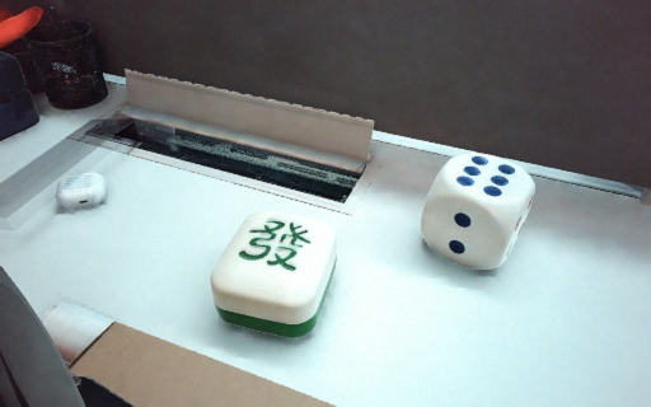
Estimate the distance from the camera to the white die seen at (496, 200). Report lengths in m.
0.398 m
What's the camera depth reading for the black cylindrical container seen at (68, 101) (m)?
0.670 m
What depth would a depth sensor at the camera report for the small white earphone case seen at (75, 196) (m)?
0.494 m
I'd like the distance from the camera to pixel (324, 162). Report lengths in m.
0.574 m
